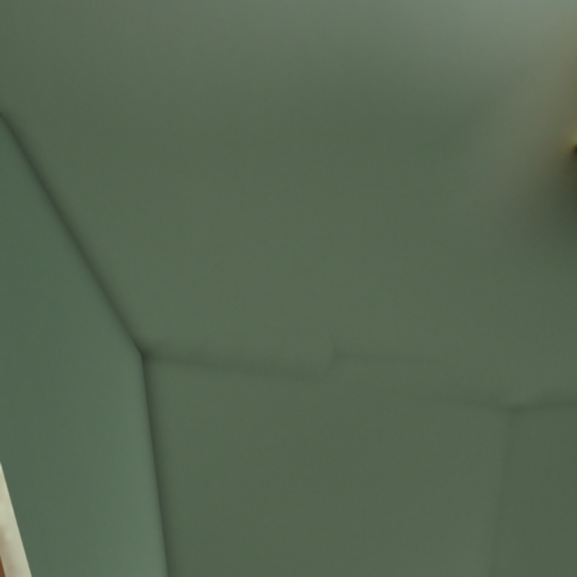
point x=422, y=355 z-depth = 168 mm
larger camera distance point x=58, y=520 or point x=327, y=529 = point x=327, y=529
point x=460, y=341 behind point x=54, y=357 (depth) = 89 mm
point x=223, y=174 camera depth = 92 mm
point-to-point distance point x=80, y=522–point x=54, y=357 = 36 mm
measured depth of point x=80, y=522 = 86 mm
